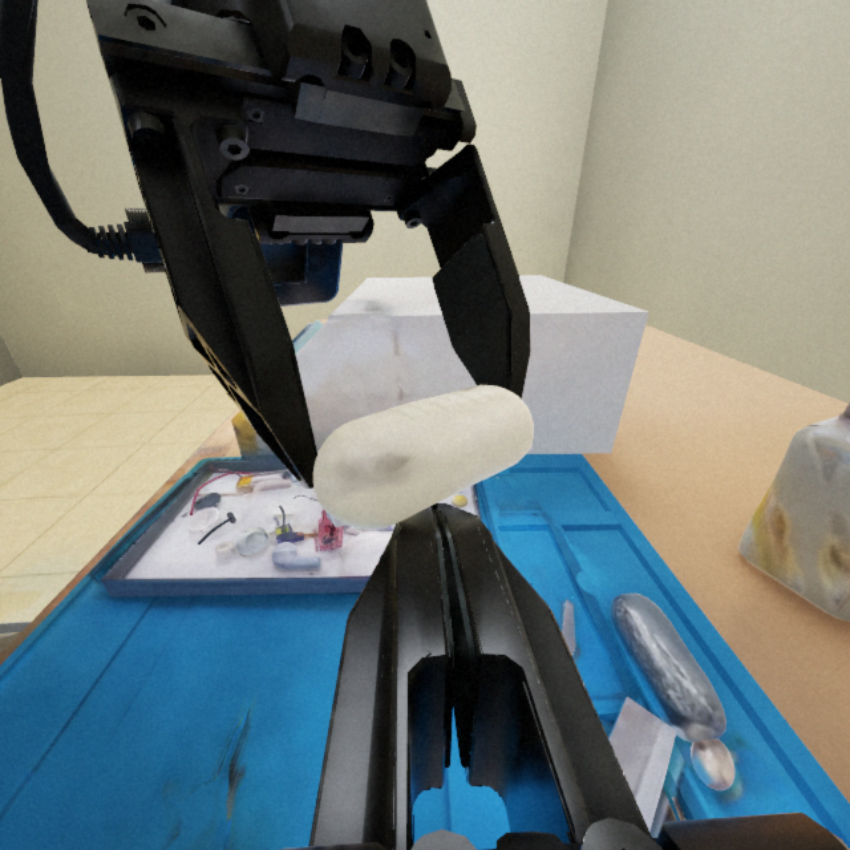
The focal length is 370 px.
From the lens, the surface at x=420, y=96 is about 8cm away.
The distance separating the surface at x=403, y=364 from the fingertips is 17cm.
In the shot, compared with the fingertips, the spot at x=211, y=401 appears higher.
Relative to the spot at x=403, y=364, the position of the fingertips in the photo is lower.
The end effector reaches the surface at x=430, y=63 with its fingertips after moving 0cm left, 10cm up and 1cm forward.
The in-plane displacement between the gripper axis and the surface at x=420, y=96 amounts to 0cm left and 10cm up.
